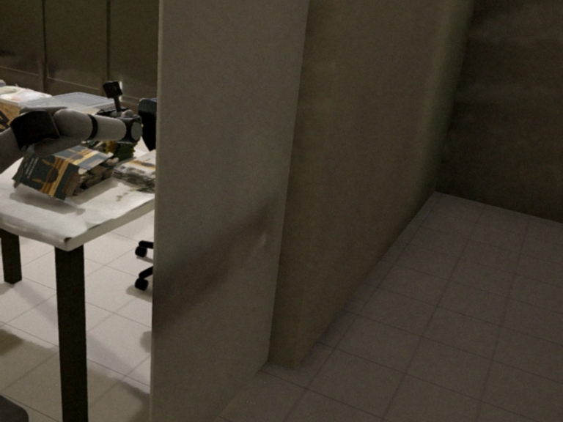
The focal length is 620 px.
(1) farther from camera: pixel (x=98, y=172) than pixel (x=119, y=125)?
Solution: Yes.
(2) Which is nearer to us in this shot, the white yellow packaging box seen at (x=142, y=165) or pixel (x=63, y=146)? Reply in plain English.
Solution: Of pixel (x=63, y=146) and the white yellow packaging box seen at (x=142, y=165), the one nearer the lens is pixel (x=63, y=146).
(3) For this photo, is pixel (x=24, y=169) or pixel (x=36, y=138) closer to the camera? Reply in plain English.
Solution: When pixel (x=24, y=169) and pixel (x=36, y=138) are compared by distance to the camera, the closer is pixel (x=36, y=138).
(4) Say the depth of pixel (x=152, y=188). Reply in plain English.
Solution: In this image, the depth of pixel (x=152, y=188) is roughly 1.93m.
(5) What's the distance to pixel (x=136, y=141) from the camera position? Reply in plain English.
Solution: Measured from the camera, pixel (x=136, y=141) is 1.58m away.
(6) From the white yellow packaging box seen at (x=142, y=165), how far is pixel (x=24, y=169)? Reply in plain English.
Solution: Straight-line distance, the white yellow packaging box seen at (x=142, y=165) to pixel (x=24, y=169): 0.36m.
